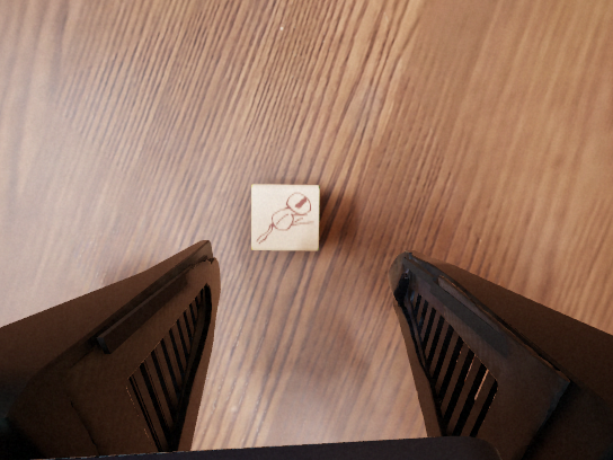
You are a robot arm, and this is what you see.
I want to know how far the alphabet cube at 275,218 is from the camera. 15.6 centimetres
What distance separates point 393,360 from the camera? 19.5 centimetres
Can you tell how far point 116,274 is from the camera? 18.6 centimetres
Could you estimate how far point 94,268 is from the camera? 18.5 centimetres
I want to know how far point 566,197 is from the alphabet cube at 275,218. 16.0 centimetres
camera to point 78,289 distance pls 18.5 centimetres
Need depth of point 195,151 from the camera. 18.3 centimetres
